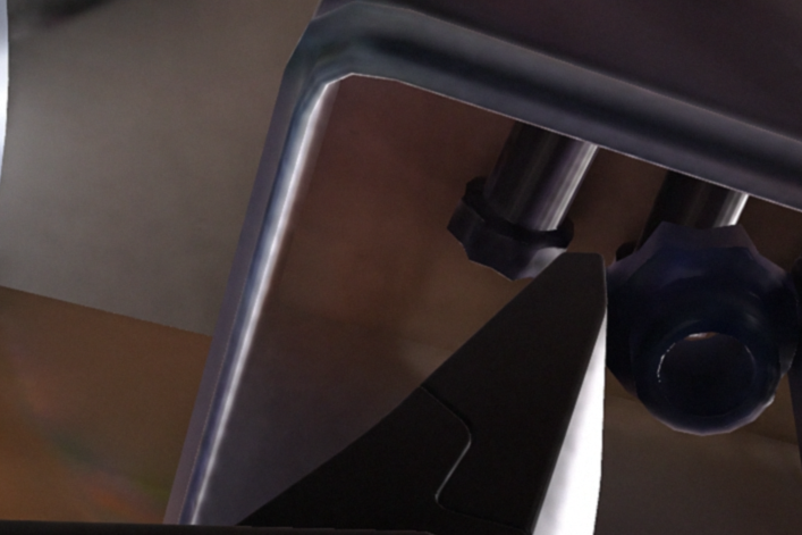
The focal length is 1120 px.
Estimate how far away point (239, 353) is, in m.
0.126
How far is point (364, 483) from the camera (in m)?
0.062
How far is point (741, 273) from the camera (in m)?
0.100
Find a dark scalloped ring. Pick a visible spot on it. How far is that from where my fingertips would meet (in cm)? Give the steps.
Where the fingertips would meet: at (675, 305), depth ≈ 10.9 cm
Dark scalloped ring: at (762, 335), depth ≈ 9.5 cm
Forward = object depth - fingertip depth = 9.5 - 10.9 = -1.4 cm
Right of the fingertips ≈ 0.6 cm
Down from the fingertips ≈ 0.1 cm
Total distance = √(forward² + right² + down²) = √((-1.4)² + 0.6² + 0.1²) = 1.5 cm
